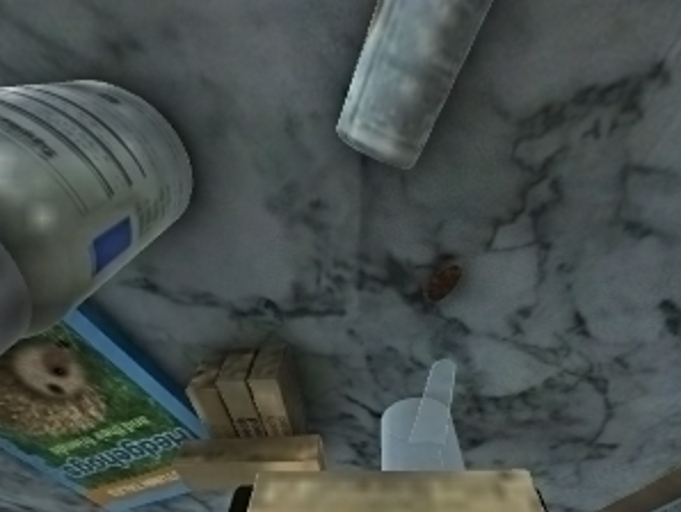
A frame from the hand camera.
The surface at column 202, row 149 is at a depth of 0.15 m.
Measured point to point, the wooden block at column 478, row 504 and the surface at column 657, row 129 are 0.15 m apart.
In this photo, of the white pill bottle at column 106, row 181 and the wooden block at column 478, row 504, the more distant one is the white pill bottle.
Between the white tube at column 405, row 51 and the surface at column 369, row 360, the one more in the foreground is the white tube at column 405, row 51.
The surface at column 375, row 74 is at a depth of 0.11 m.
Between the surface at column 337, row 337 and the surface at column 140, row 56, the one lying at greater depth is the surface at column 337, row 337.
